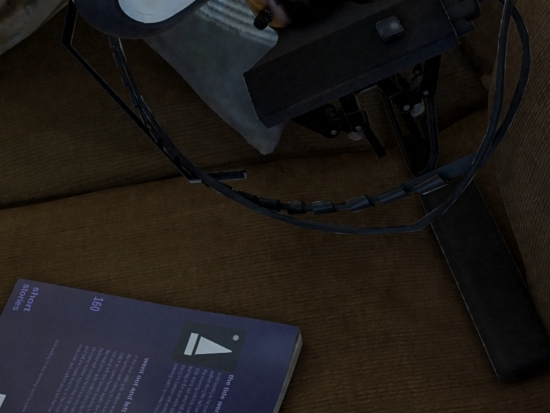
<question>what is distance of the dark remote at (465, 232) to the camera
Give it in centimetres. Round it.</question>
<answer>99 cm.</answer>
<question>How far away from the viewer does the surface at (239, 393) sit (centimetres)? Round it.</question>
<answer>89 cm.</answer>
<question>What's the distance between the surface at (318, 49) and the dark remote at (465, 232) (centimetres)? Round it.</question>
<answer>24 cm.</answer>
